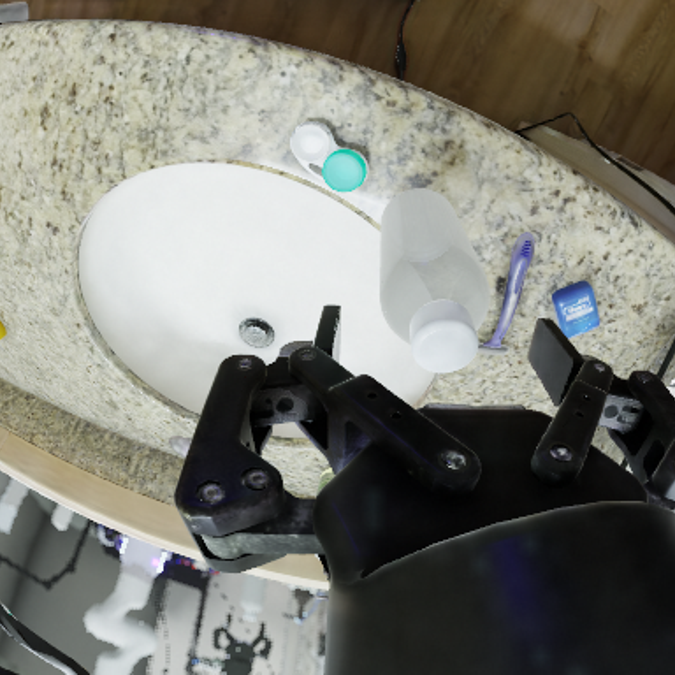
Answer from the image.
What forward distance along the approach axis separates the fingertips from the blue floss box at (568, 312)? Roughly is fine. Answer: ~13 centimetres.
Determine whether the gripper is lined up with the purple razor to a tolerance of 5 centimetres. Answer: No.
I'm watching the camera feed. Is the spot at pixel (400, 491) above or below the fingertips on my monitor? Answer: Below.
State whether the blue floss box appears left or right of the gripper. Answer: Right.
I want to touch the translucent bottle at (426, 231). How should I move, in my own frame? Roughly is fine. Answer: Left: 0 centimetres / up: 3 centimetres / forward: 5 centimetres.
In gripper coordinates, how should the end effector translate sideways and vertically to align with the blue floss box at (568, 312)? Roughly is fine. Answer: Right: 14 centimetres / down: 6 centimetres.
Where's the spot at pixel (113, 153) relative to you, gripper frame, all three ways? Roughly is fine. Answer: Left: 25 centimetres / up: 9 centimetres / forward: 14 centimetres.
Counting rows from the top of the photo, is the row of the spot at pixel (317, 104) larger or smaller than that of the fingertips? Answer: Smaller.
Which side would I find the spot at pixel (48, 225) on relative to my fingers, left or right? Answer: Left.
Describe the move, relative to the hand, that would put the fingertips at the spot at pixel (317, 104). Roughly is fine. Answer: Left: 7 centimetres / up: 10 centimetres / forward: 13 centimetres.
